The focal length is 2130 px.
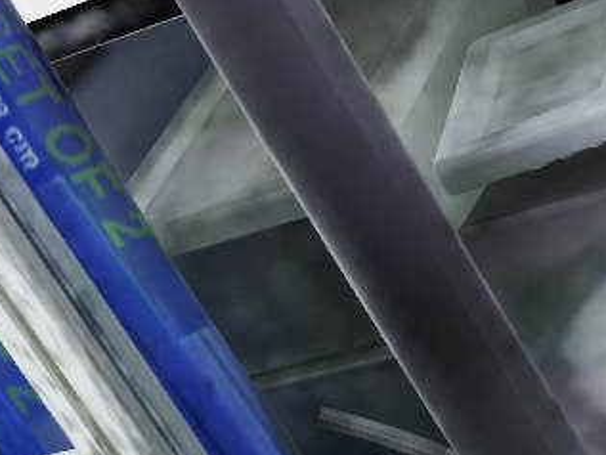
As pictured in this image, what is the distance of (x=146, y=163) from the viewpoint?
60.94 inches

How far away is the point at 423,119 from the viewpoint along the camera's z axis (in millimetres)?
1489

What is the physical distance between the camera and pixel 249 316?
58.14 inches

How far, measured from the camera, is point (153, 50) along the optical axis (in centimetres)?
165.3

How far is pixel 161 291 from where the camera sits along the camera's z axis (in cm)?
129.1

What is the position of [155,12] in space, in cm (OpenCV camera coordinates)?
(-8.8, -12.8, 127.1)

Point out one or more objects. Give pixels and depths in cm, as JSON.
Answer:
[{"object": "grey lid", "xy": [540, 117], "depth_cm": 133.7}]

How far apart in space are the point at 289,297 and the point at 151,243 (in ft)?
0.600

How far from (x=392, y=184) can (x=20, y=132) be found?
2.363ft

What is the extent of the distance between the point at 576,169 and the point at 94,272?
1.035 ft

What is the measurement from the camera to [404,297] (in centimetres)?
52.6

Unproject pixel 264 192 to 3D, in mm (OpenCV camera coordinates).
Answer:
(-25, -23, 1389)

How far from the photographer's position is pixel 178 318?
4.262 ft

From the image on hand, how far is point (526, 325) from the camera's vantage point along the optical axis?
1391 millimetres
